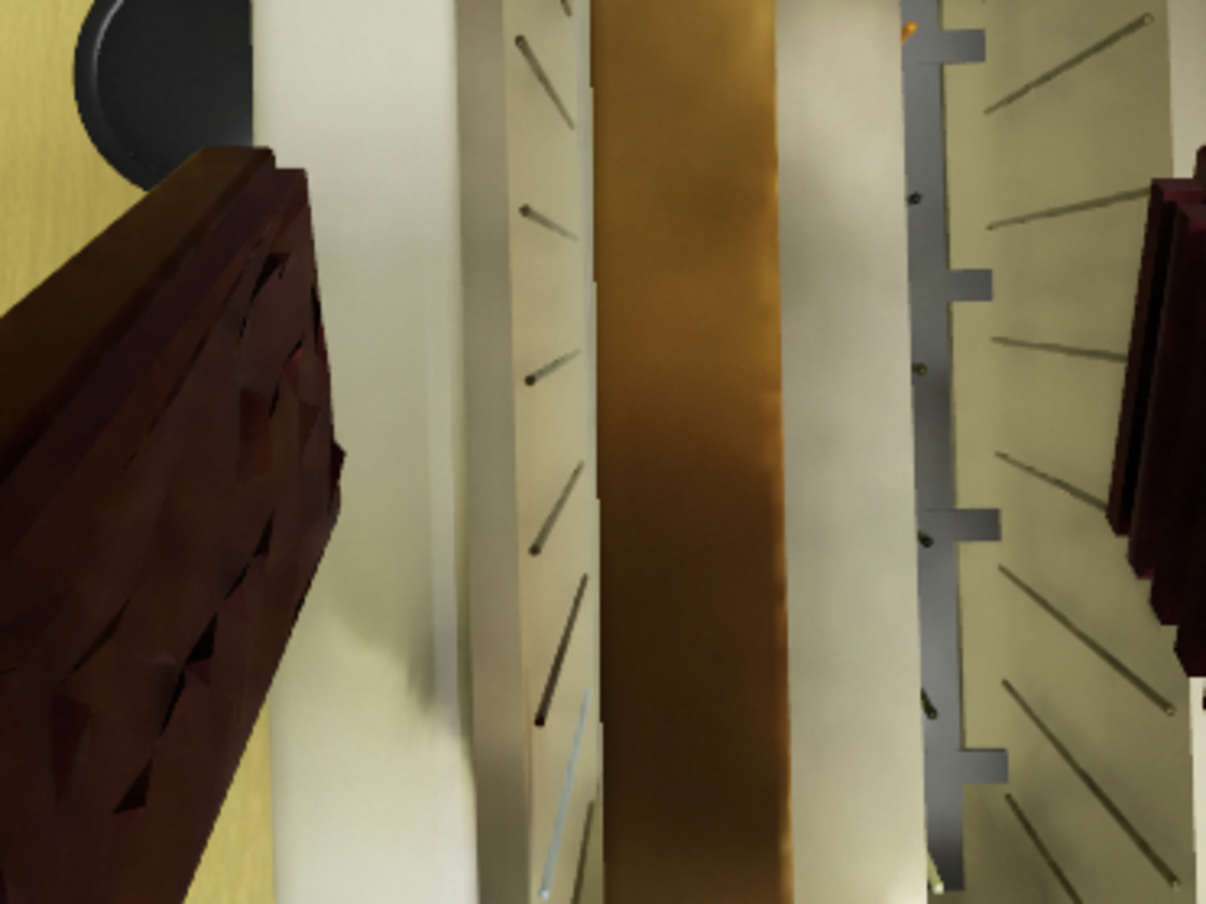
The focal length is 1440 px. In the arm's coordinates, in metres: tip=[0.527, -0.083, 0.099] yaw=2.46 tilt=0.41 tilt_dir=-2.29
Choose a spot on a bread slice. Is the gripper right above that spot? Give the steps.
Bread slice: pixel (666, 795)
Where the gripper would land: (700, 327)
Gap right in the image: about -0.003 m
Gap up in the image: about -0.041 m
Image right, in the arm's axes = (cos(yaw), sin(yaw)) = (cos(2.46), sin(2.46)) = (-0.777, 0.630)
Image up, in the arm's axes = (-sin(yaw), cos(yaw)) = (-0.630, -0.777)
Move = gap right * image right + gap up * image up = -0.003 * (-0.777, 0.630) + (-0.041) * (-0.630, -0.777) = (0.028, 0.030) m
New position = tip + move = (0.527, -0.083) + (0.028, 0.030) = (0.555, -0.053) m
Distance to move = sqrt(0.028^2 + 0.030^2) = 0.041 m
Lined up (within 0.02 m)? 0.041 >= 0.02, so no
